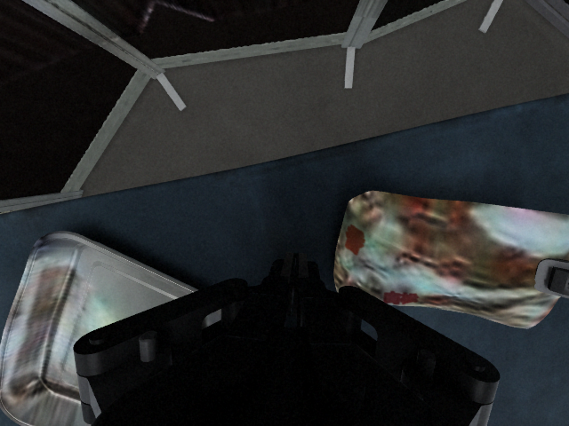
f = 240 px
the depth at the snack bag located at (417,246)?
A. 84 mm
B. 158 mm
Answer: B. 158 mm
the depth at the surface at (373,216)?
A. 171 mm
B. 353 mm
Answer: A. 171 mm
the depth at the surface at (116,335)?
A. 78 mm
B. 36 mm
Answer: A. 78 mm
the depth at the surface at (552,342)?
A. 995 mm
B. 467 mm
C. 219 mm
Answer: C. 219 mm
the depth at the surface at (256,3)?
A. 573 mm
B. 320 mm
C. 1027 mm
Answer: A. 573 mm
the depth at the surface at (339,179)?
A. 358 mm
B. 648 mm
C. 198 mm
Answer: C. 198 mm
